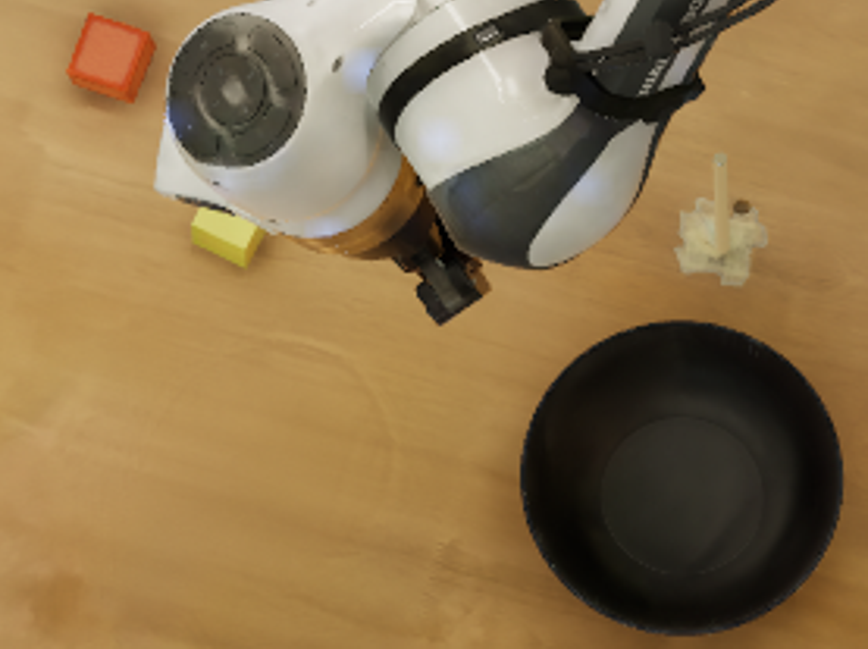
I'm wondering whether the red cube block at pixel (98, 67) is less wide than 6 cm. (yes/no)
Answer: Yes.
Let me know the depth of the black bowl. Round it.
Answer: Roughly 252 cm.
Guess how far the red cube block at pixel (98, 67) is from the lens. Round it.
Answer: Roughly 260 cm.
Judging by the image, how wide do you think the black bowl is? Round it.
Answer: Roughly 17 cm.
